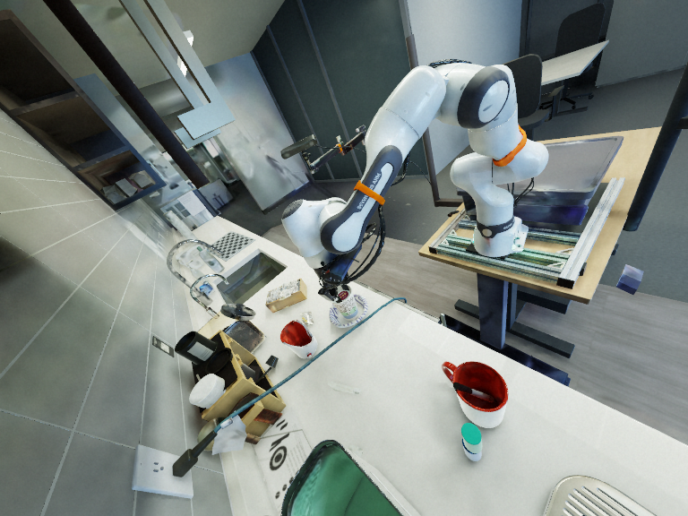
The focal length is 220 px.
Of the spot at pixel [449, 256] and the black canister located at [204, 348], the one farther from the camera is the spot at pixel [449, 256].
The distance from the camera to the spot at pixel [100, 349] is 0.456 meters.
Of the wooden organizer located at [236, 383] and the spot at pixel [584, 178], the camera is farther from the spot at pixel [584, 178].
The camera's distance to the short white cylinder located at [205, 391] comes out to 0.502 meters.
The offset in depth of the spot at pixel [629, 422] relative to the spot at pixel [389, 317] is -0.353 meters.
